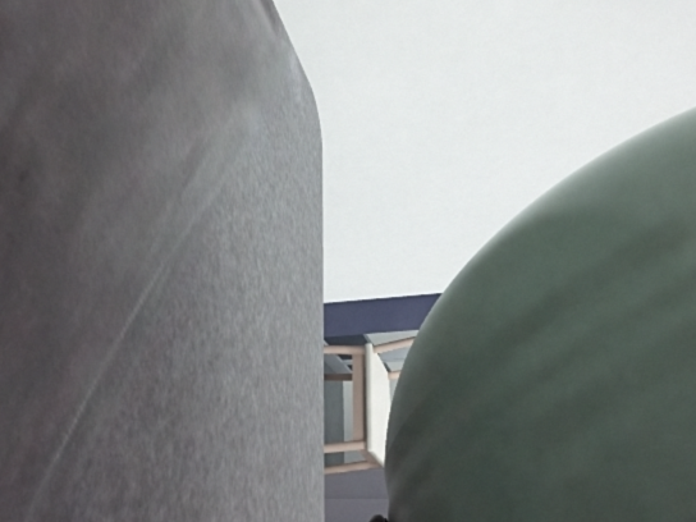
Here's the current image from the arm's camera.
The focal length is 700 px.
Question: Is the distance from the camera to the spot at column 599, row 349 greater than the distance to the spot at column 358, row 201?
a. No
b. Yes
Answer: a. No

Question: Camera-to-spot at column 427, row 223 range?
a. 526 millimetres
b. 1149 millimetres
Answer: b. 1149 millimetres

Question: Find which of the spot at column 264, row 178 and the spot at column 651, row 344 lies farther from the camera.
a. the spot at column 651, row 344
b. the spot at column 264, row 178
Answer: b. the spot at column 264, row 178

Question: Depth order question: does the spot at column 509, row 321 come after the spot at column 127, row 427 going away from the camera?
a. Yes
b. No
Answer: b. No

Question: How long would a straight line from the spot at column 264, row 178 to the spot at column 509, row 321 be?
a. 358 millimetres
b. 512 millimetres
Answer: b. 512 millimetres

